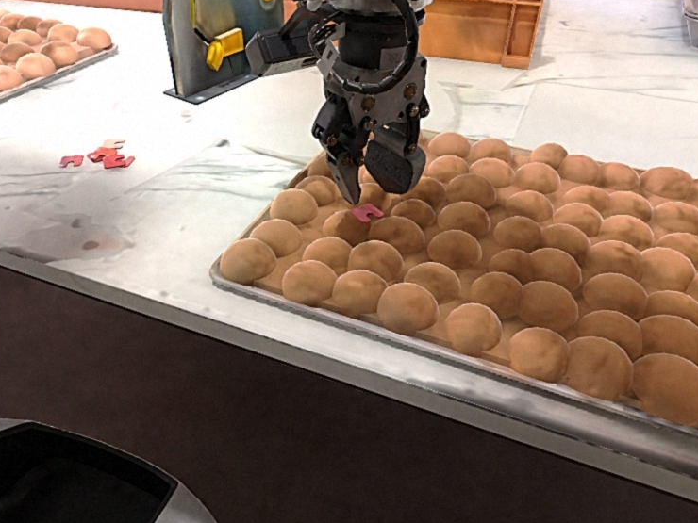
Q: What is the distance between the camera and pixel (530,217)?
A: 20.5 inches
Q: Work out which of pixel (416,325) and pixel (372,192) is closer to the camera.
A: Pixel (416,325)
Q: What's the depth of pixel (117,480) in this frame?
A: 32.3 inches
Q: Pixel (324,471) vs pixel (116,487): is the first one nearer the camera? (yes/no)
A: No
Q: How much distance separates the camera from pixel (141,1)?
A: 41.5 inches
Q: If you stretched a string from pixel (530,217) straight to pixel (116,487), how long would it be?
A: 27.2 inches
